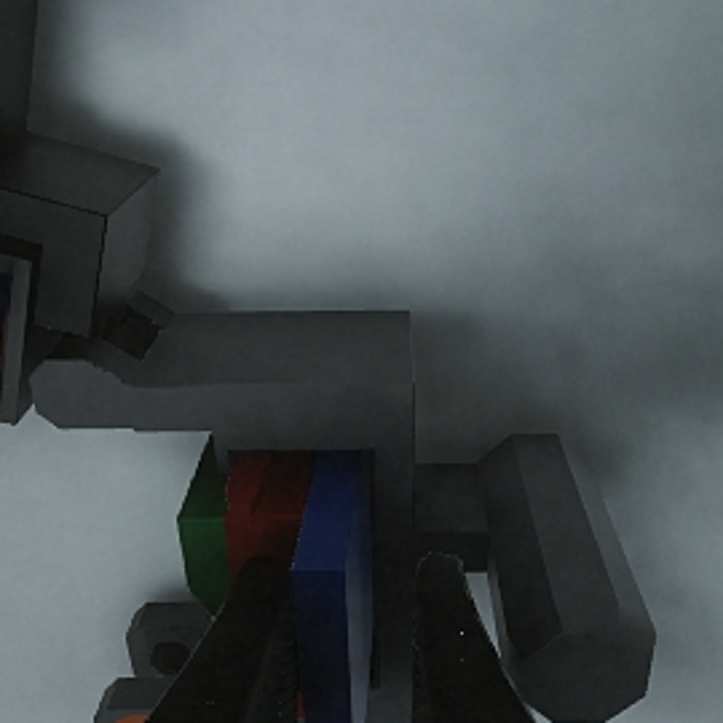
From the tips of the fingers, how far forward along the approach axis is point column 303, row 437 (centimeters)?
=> Around 1.4 centimeters.
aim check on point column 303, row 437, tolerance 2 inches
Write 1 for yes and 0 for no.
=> 1
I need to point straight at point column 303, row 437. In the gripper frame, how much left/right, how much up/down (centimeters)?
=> 0.8 centimeters to the left, 2.3 centimeters up.
